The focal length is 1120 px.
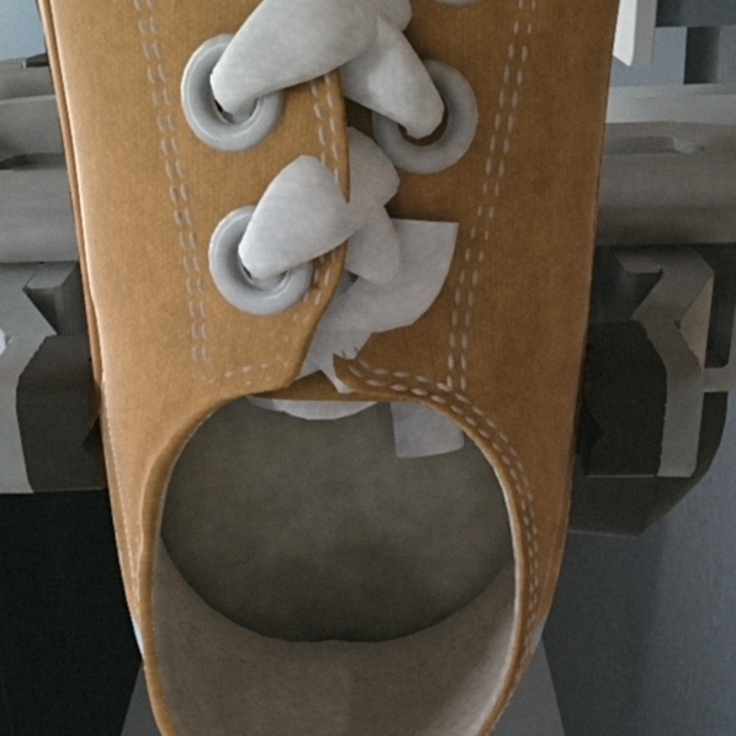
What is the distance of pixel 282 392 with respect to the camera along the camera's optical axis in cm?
12.5

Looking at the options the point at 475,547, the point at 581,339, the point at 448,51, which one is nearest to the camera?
the point at 448,51

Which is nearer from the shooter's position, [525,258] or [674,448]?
[525,258]

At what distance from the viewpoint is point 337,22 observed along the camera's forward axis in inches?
4.30

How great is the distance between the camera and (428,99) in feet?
0.376

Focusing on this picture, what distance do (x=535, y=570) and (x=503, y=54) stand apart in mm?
63

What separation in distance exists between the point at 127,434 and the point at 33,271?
0.207ft

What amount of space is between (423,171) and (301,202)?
0.015 m

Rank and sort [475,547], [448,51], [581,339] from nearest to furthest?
1. [448,51]
2. [581,339]
3. [475,547]

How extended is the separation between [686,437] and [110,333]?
0.076 meters

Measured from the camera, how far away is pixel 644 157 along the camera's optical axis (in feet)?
0.715

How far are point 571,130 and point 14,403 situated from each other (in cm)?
7.9

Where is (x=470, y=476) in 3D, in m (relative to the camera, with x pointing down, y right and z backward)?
(0.017, 0.016, -0.171)

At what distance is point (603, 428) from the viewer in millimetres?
149

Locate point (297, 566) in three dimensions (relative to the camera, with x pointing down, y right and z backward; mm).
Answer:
(32, -11, -177)

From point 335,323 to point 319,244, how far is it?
1.1 centimetres

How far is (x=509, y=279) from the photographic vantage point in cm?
12.8

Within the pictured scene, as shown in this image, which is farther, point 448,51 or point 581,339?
point 581,339

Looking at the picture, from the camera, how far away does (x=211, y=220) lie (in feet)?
0.388

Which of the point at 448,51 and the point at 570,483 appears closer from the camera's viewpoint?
the point at 448,51

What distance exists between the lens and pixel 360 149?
11.6cm

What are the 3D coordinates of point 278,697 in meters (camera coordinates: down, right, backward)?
(0.049, -0.013, -0.166)

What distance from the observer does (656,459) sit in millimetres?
151
